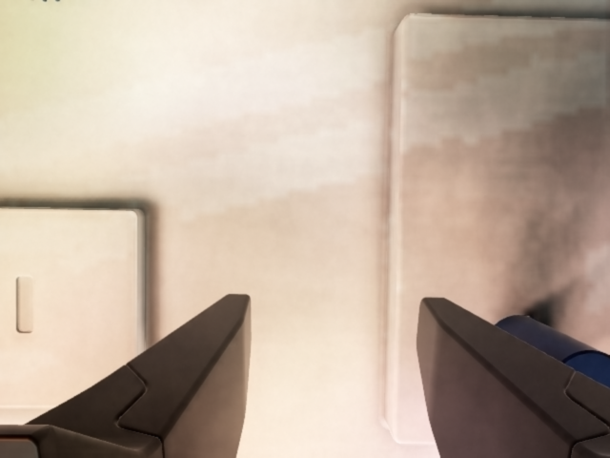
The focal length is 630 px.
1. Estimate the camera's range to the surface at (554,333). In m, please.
About 0.136 m.
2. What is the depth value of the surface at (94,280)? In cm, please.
About 15.7 cm.
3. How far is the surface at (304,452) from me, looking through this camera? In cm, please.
About 17.0 cm.
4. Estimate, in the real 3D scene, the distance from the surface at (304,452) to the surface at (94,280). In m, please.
About 0.072 m.
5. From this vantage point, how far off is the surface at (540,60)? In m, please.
About 0.153 m.
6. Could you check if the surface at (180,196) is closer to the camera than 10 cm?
No.
